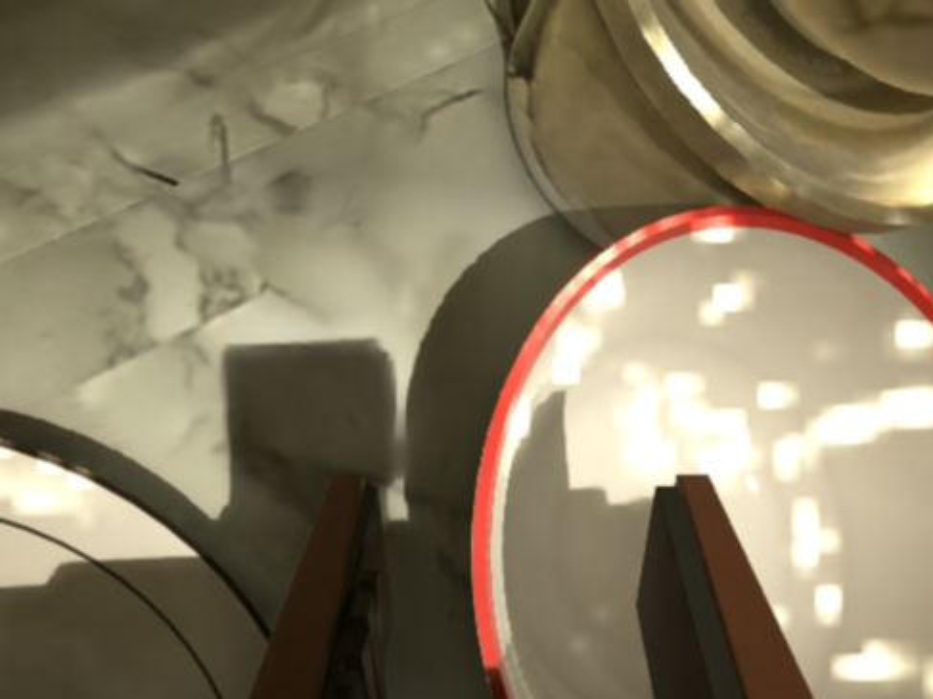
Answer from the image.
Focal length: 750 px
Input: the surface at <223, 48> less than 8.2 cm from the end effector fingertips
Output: No
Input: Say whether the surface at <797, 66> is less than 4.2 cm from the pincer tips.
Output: No
